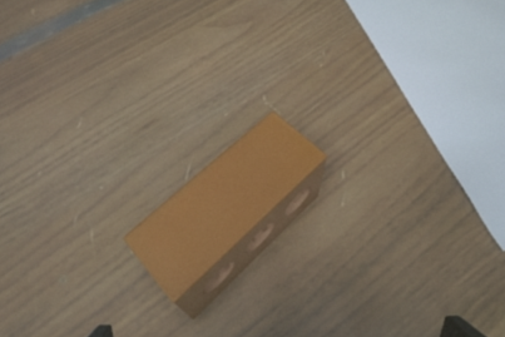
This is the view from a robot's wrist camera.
Relative distance to fingertips: is the brown block seen at x=262, y=201 or the white paper seen at x=484, y=68 closer?
Answer: brown block
